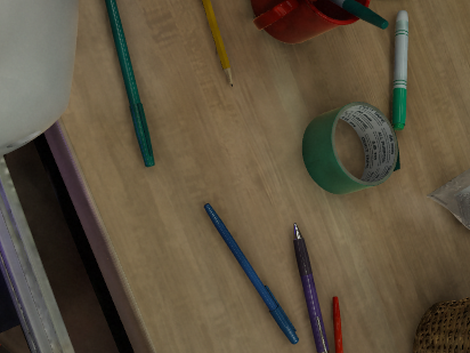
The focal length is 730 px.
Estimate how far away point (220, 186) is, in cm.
64.4
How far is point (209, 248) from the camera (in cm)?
62.7
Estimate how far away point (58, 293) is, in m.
0.823
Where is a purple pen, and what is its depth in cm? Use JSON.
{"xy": [314, 302], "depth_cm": 67.3}
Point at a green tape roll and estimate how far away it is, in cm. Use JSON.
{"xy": [322, 141], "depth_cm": 67.9}
